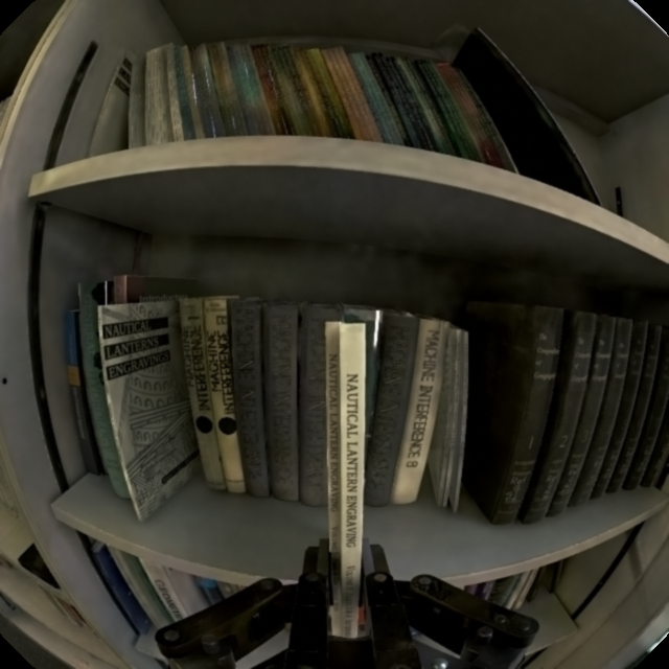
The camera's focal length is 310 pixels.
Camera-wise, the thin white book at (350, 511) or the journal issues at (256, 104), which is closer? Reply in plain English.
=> The thin white book.
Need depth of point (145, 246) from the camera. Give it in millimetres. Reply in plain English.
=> Depth: 463 mm.
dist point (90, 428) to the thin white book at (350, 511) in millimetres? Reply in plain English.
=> My estimate is 395 mm.
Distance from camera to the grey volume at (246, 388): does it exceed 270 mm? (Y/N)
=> Y
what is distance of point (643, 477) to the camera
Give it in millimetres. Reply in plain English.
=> Around 310 mm.
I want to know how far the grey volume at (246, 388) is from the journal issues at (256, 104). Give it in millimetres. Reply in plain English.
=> Roughly 335 mm in a straight line.
